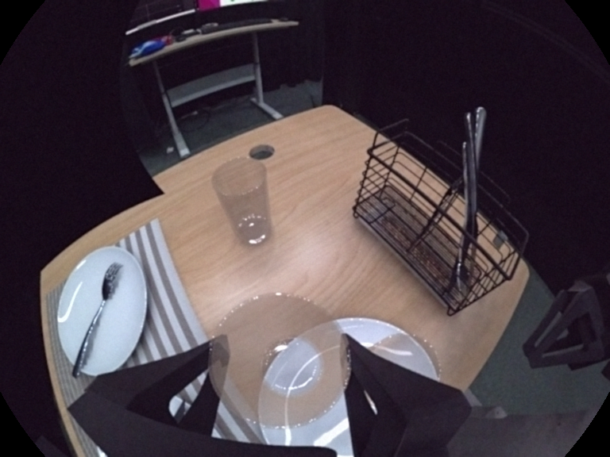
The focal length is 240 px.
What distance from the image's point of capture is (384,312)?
272 mm

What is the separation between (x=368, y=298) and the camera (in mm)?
283

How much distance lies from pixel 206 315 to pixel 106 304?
0.557ft

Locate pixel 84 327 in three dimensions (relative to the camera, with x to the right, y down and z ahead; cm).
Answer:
(-32.9, 14.8, 22.5)

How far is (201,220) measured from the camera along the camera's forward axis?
0.35 meters

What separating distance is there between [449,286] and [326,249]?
0.17m

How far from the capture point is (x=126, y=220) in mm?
343

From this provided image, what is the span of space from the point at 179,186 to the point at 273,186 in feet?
0.58

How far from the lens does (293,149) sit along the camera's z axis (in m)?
0.44

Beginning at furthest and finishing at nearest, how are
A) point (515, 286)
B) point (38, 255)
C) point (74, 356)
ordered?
point (515, 286)
point (74, 356)
point (38, 255)

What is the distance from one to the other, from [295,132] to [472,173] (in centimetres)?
36.9

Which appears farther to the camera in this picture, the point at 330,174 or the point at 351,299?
the point at 330,174

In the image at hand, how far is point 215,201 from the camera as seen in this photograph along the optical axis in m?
0.37

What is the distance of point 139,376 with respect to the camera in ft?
0.17

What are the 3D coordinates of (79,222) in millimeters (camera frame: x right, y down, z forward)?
(-17, 0, 12)

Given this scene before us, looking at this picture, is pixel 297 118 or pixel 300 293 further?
pixel 297 118

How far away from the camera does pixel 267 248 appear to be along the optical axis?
1.053ft
